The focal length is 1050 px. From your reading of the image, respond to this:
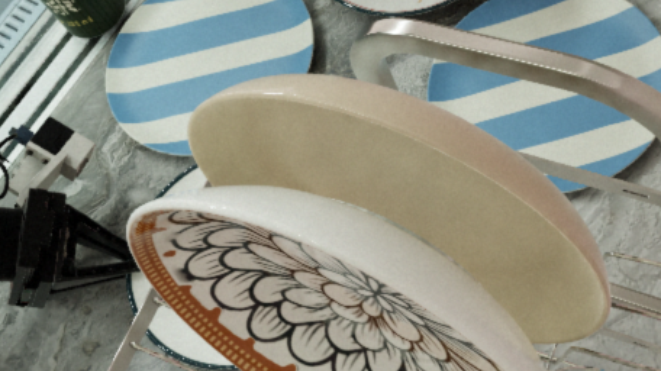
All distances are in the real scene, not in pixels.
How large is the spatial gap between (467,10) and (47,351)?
1.532ft

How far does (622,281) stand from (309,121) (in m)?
0.42

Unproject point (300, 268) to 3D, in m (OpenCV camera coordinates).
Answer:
(-0.013, 0.036, 0.459)

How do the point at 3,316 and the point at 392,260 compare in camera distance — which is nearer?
the point at 392,260

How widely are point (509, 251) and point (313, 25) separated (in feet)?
1.76

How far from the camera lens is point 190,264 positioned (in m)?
0.47

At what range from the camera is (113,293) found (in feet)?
2.98

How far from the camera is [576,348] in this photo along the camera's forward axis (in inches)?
17.88

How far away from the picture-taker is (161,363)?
86.7 centimetres

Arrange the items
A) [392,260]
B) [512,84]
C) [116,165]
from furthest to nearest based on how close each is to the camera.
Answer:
[116,165], [512,84], [392,260]

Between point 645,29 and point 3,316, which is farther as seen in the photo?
point 3,316

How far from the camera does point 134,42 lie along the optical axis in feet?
3.31

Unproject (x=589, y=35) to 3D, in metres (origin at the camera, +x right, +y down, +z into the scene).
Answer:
(0.219, -0.127, 0.875)

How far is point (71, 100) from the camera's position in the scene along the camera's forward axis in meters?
1.01

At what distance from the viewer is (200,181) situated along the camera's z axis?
2.976 feet

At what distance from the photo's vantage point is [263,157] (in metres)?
0.50

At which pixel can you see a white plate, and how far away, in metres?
[426, 363], 0.473 metres

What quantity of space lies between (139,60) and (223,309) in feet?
1.80
